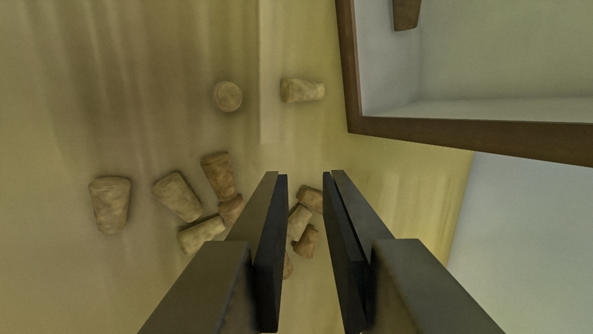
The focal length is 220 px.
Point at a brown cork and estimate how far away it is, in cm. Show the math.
Position in the image: (222, 183)
Edge pixels: (212, 155), (233, 198)
Span in pixels = √((233 - 212)² + (198 - 155)²) = 48 px
Actual span ≈ 3.8 cm
Depth = focal length × actual span / span in pixels = 220 × 3.8 / 48 = 17.4 cm
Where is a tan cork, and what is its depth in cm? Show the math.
Position in the image: (171, 187)
Edge pixels: (162, 179), (192, 221)
Span in pixels = √((192 - 162)² + (221 - 179)²) = 52 px
Actual span ≈ 3.9 cm
Depth = focal length × actual span / span in pixels = 220 × 3.9 / 52 = 16.5 cm
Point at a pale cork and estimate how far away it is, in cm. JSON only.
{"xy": [199, 234], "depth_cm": 17.9}
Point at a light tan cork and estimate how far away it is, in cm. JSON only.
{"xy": [228, 92], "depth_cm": 14.0}
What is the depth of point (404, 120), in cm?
15.5
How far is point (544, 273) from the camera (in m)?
0.248
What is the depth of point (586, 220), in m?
0.219
